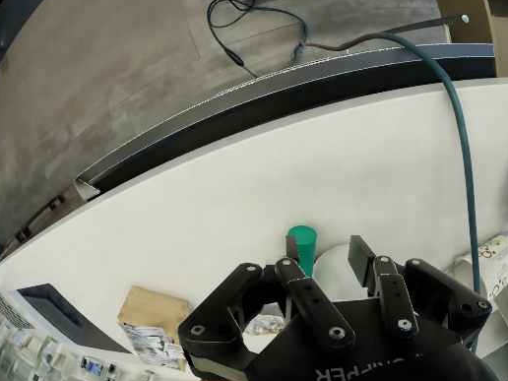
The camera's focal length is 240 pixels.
### In which direction and by how much should the end effector translate sideways to align with point (112, 313)?
Left: 349 mm.

### Point (99, 220), relative to the gripper: left side or right side?
Left.

### Give the two-axis move, ignoring depth, that centers the gripper on point (367, 103).
Right: 41 mm, then up: 108 mm.

### Distance the end effector must still advance to draw even with point (99, 220)?
Around 59 mm.

